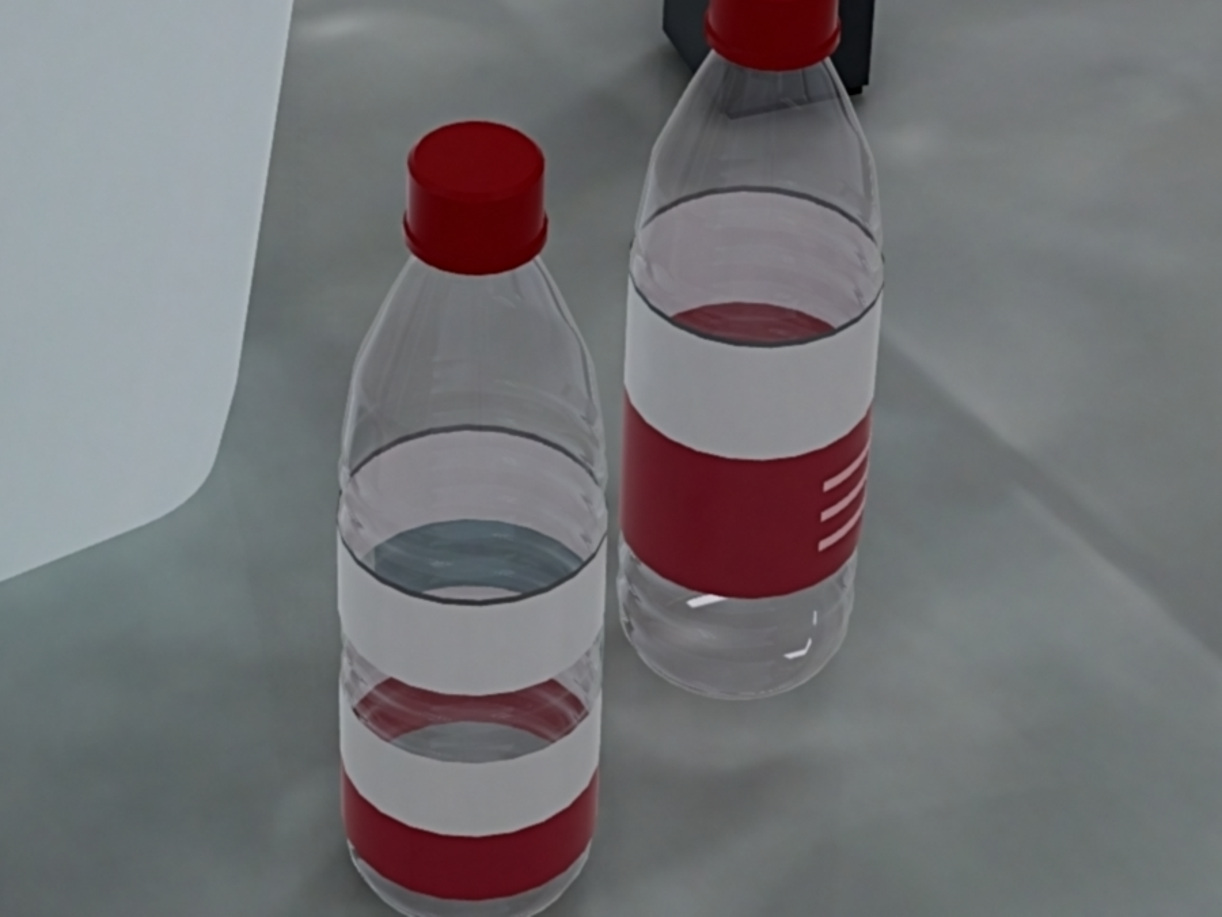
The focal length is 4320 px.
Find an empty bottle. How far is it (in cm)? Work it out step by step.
Pixel: (452, 347)
Edges: (336, 518), (607, 518)
Size in the image = 607 - 336 = 271 px
Real size: about 6.4 cm
Depth = focal length * real size / size in the image = 4320 * 6.4 / 271 = 102.0 cm
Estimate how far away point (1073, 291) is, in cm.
129.5
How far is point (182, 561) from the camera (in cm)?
119.0
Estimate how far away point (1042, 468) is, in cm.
122.8
